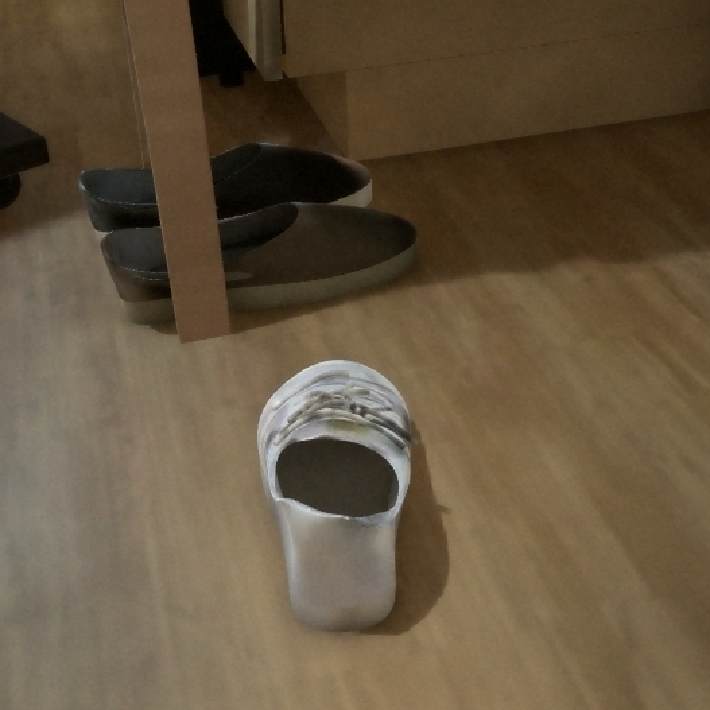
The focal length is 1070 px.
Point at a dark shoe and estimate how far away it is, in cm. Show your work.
Pixel: (311, 240)
Edge pixels: (314, 203), (326, 300)
Size in pixels = sqrt((326 - 314)^2 + (300 - 203)^2) = 98 px
True size: about 8.2 cm
Depth = focal length * true size / size in pixels = 1070 * 8.2 / 98 = 89.5 cm
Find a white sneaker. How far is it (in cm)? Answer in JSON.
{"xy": [311, 466], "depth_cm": 68.9}
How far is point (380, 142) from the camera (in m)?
1.123
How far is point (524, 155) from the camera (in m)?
1.125
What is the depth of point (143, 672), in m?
0.587
